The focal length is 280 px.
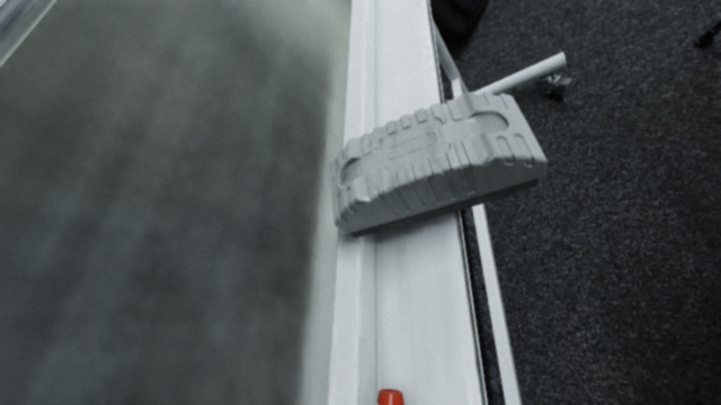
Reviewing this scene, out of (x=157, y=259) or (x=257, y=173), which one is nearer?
(x=157, y=259)

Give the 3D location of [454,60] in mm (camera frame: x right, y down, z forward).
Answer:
(392, -594, 1172)

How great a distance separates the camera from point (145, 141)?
15.26 inches

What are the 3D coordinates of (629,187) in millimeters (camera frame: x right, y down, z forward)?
(646, -37, 676)

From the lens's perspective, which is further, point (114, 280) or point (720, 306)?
point (720, 306)

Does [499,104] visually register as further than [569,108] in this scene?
No

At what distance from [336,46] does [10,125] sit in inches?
31.00

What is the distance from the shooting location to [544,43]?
951 millimetres

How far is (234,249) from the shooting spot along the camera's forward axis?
1.489 ft

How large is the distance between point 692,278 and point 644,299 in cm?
8.9

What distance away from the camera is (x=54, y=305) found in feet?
0.932

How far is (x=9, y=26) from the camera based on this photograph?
0.266 ft

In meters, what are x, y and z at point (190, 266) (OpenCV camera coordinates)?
(-0.238, 0.090, 0.395)

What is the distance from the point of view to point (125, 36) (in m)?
0.399

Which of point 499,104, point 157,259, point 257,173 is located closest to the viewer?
point 499,104

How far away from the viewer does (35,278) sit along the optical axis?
0.913 ft

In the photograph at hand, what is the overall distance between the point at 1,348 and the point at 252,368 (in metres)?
0.268

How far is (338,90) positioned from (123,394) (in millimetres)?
786

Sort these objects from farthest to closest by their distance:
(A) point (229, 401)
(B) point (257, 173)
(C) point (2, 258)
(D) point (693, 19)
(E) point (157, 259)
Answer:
(D) point (693, 19), (B) point (257, 173), (A) point (229, 401), (E) point (157, 259), (C) point (2, 258)

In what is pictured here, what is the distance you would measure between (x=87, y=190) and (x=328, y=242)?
0.410 metres

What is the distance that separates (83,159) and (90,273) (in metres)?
0.134

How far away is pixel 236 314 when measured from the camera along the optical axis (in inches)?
16.91

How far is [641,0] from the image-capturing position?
2.676 ft
